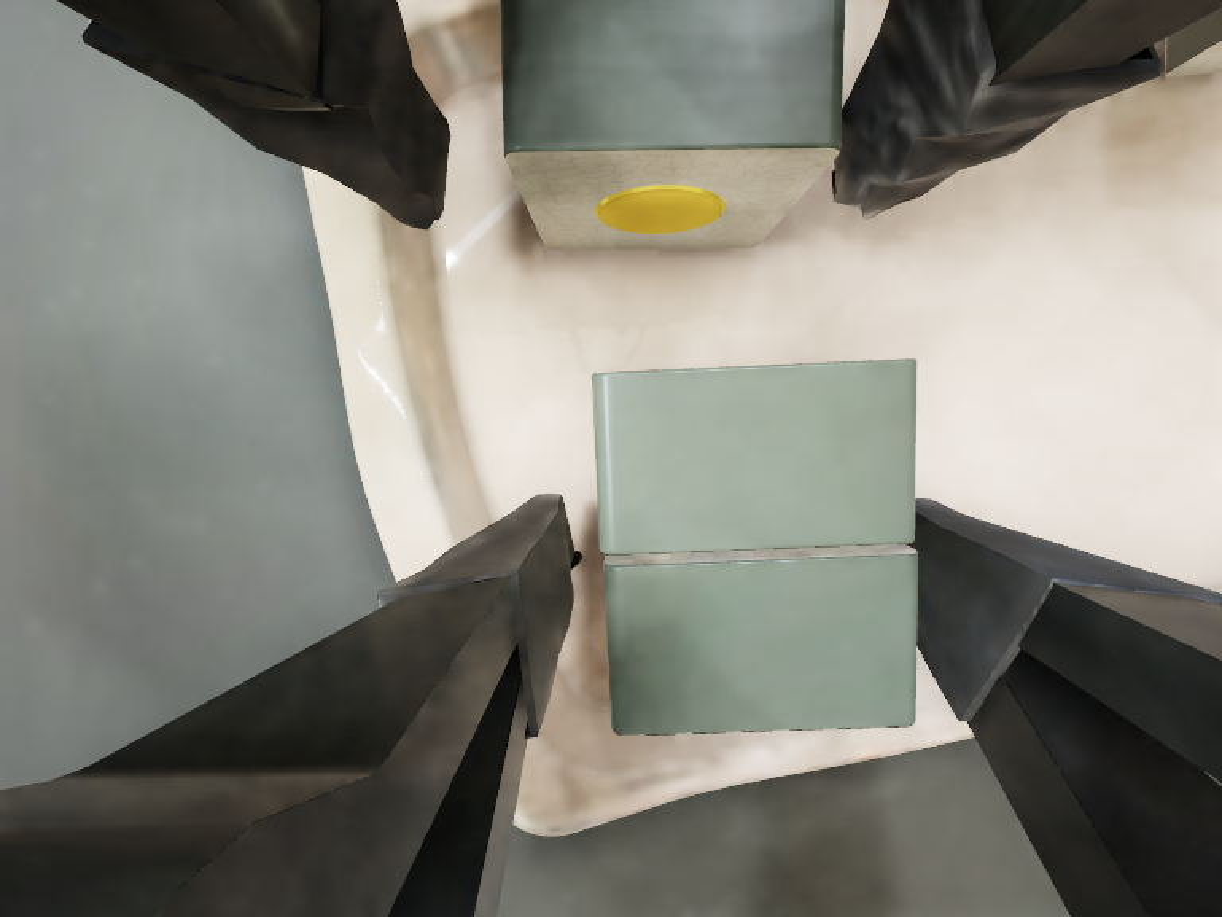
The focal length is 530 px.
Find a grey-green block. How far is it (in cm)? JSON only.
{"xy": [799, 424], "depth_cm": 6.0}
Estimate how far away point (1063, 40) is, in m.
0.042
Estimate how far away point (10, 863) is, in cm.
1.9
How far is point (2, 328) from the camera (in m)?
0.100
